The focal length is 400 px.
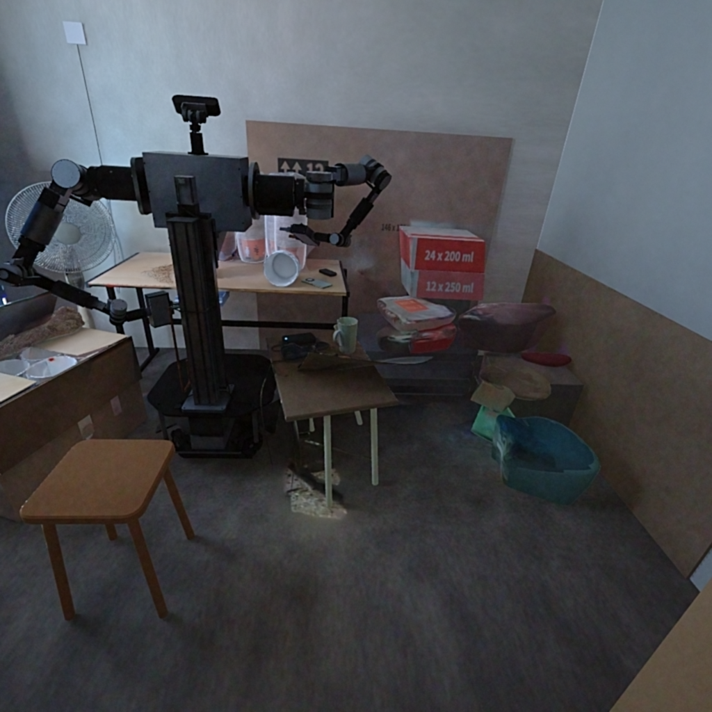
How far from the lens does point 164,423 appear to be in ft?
5.496

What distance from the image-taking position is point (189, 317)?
1.439 meters

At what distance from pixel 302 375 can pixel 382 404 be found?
35.6 centimetres

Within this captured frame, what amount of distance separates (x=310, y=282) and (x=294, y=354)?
48.4 centimetres

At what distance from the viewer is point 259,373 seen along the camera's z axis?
189.6 cm

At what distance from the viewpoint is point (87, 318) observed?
228.7cm

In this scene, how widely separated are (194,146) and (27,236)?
0.651m

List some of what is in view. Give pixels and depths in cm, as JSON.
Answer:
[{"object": "cup", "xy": [346, 323], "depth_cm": 182.2}]

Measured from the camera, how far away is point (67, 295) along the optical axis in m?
1.507

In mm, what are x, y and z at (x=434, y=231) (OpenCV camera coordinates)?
(459, -732, 2354)

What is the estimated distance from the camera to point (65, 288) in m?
1.504

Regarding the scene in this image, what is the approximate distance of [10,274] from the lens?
1360 millimetres

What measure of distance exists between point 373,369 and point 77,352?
48.46 inches

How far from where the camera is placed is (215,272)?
1.466 metres

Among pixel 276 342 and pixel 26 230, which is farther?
pixel 276 342

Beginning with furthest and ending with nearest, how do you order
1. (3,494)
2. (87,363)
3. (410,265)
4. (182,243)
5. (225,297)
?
(410,265), (225,297), (87,363), (3,494), (182,243)

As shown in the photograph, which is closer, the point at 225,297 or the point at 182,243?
the point at 182,243

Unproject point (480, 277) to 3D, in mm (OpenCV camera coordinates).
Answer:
(697, -440, 2240)
